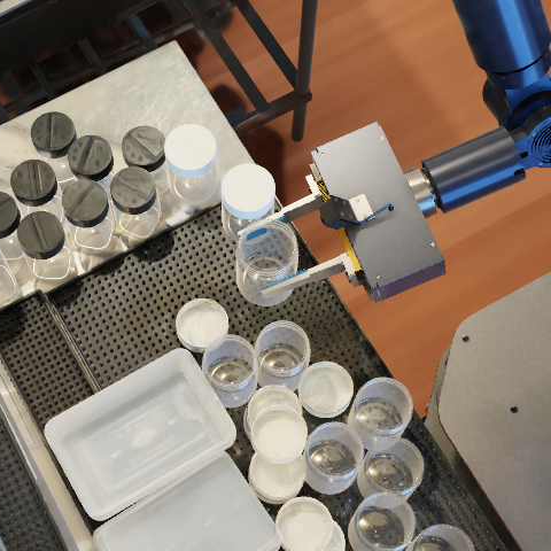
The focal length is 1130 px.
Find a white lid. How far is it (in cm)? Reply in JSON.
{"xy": [333, 394], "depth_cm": 128.5}
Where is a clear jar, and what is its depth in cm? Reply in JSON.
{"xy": [269, 250], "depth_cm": 118.2}
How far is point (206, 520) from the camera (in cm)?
121.1
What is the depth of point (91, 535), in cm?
124.4
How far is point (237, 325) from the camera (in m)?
1.33
